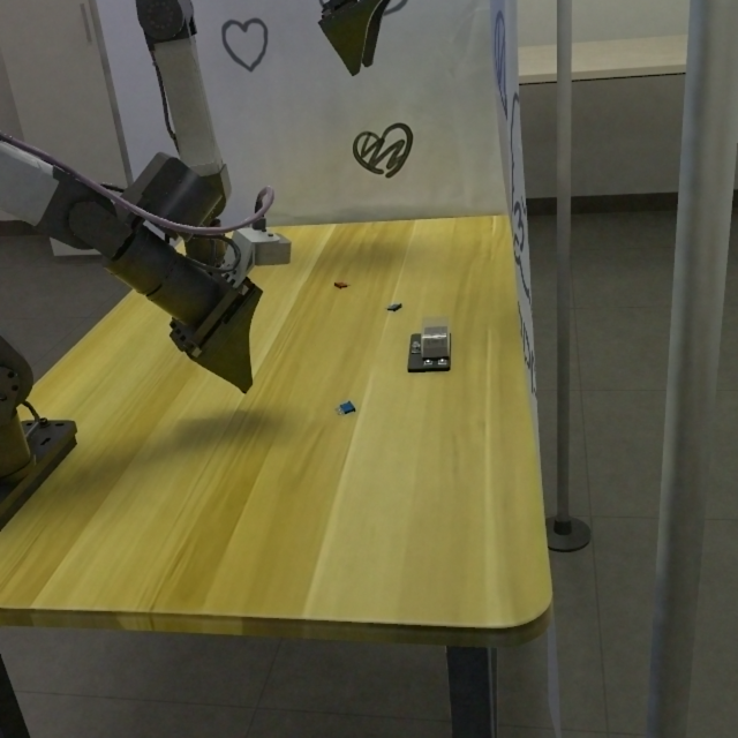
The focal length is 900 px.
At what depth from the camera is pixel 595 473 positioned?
2.142 metres

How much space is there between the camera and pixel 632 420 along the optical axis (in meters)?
2.347

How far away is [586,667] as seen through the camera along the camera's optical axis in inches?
62.81

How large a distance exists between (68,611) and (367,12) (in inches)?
33.90

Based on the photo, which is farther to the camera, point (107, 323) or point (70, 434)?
point (107, 323)

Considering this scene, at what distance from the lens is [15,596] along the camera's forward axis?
2.437ft

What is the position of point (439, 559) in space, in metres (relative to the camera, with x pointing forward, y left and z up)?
(0.735, -0.058, -0.157)

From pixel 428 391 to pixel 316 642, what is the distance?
2.897 ft

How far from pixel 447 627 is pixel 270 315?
67.6 centimetres

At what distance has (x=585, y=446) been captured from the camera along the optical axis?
2252mm

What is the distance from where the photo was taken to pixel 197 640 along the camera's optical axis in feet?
5.739

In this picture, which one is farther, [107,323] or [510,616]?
[107,323]

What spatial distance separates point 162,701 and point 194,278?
3.338ft

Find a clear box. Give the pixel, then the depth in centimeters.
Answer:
[437, 330], 106.0 centimeters

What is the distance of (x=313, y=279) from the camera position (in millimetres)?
1369

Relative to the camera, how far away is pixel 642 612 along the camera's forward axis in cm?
170.5

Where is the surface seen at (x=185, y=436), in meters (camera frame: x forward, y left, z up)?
(0.962, 0.198, -0.072)

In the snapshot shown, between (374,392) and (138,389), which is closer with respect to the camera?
(374,392)
